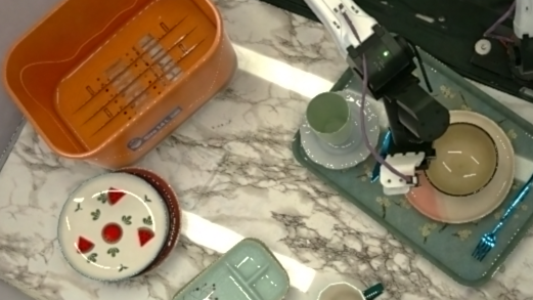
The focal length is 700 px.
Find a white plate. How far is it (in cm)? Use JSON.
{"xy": [106, 209], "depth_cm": 132.1}
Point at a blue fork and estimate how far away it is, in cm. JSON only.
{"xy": [487, 238], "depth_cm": 123.8}
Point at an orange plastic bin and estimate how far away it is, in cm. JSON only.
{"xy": [89, 24], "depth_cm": 134.5}
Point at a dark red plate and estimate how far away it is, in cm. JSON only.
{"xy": [166, 202], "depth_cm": 131.3}
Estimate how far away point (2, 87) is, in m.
1.394
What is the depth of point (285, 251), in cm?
129.5
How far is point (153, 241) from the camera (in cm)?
130.3
